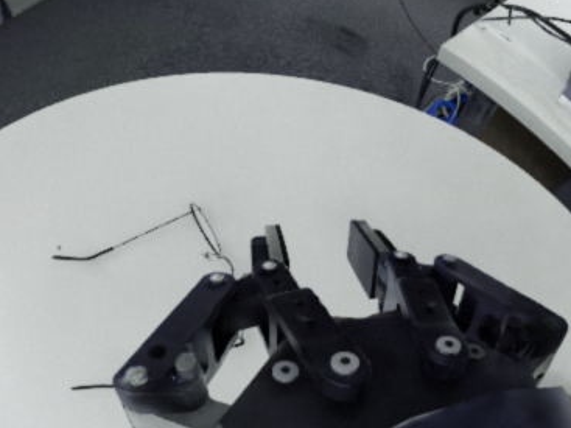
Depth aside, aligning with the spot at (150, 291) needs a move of 11.1 cm left and 9.0 cm down.
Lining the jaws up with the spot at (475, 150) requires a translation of 23.1 cm right and 1.5 cm up.
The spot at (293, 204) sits 15.0 cm from the gripper's fingertips.
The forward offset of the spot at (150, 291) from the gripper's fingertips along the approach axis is 8.9 cm.
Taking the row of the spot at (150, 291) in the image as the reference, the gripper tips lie above it.
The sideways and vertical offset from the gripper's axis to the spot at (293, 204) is 1.2 cm right and 3.5 cm down.
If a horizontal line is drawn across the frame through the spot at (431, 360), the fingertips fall above it.
